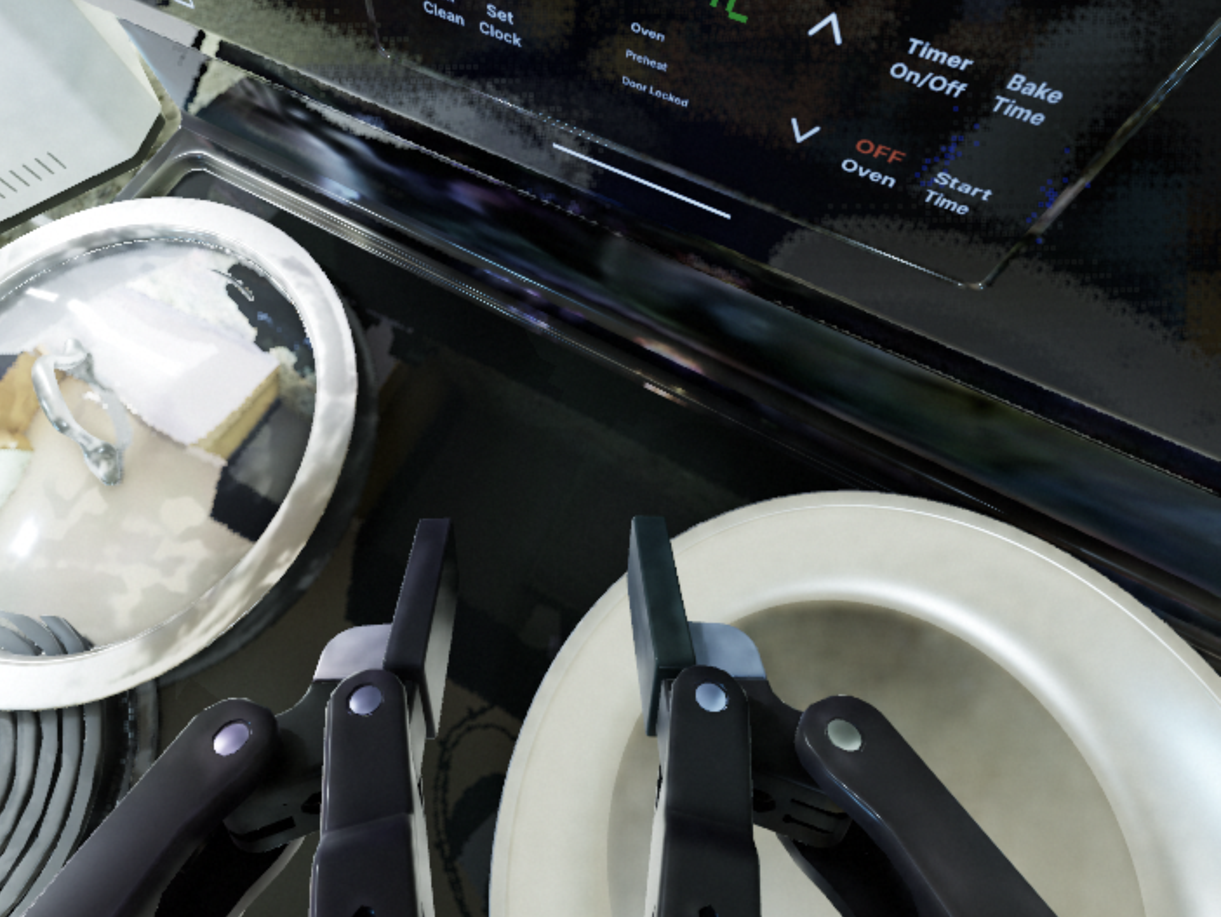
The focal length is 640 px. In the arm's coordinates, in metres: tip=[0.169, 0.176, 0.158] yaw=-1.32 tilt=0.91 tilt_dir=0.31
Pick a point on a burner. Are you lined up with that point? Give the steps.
Burner: pixel (2, 756)
Spot straight below the gripper: (577, 596)
Offset right in the picture ≈ -0.291 m
Offset up in the picture ≈ -0.077 m
Picture right, in the arm's axes = (cos(yaw), sin(yaw)) = (cos(-1.32), sin(-1.32)) = (0.248, -0.969)
Picture up, in the arm's axes = (-sin(yaw), cos(yaw)) = (0.969, 0.248)
Move = offset right · picture right + offset up · picture up = -0.291 · (0.248, -0.969) + (-0.077) · (0.969, 0.248) = (-0.147, 0.263) m
New position = tip + move = (0.169, 0.176) + (-0.147, 0.263) = (0.022, 0.439) m
Distance to move = √((-0.147)² + 0.263²) = 0.301 m
Lined up (within 0.02 m)? 0.301 ≥ 0.02, so no
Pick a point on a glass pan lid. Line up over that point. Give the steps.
Glass pan lid: pixel (133, 423)
Spot straight below the gripper: (577, 596)
Offset right in the picture ≈ -0.256 m
Offset up in the picture ≈ 0.094 m
Picture right, in the arm's axes = (cos(yaw), sin(yaw)) = (cos(-1.32), sin(-1.32)) = (0.248, -0.969)
Picture up, in the arm's axes = (-sin(yaw), cos(yaw)) = (0.969, 0.248)
Move = offset right · picture right + offset up · picture up = -0.256 · (0.248, -0.969) + 0.094 · (0.969, 0.248) = (0.028, 0.271) m
New position = tip + move = (0.169, 0.176) + (0.028, 0.271) = (0.197, 0.447) m
Distance to move = √(0.028² + 0.271²) = 0.272 m
Already lined up (within 0.02 m)? 0.272 ≥ 0.02, so no
